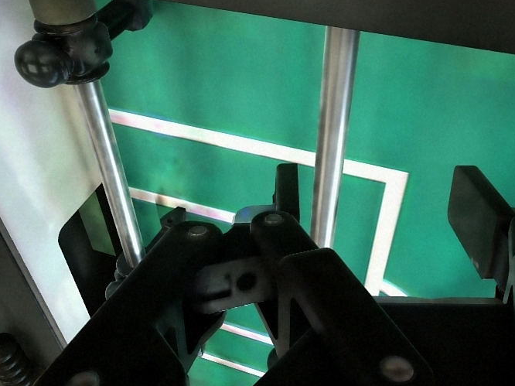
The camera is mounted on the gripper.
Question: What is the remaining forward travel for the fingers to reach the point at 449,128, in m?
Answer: About 0.144 meters along the axis.

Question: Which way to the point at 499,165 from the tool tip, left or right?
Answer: Should be right.

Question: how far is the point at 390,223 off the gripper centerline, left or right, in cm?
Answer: It's 5.1 centimeters right.

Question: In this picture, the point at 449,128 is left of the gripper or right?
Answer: right

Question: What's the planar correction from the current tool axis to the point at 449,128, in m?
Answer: Go 0.074 meters right and 0.029 meters down.

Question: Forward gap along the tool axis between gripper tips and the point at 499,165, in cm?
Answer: Close to 14.0 centimeters.

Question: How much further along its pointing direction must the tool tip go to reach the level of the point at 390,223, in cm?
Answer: Estimated 17.9 centimeters.

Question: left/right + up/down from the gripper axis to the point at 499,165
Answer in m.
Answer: You'd move 0.109 meters right and 0.053 meters down.

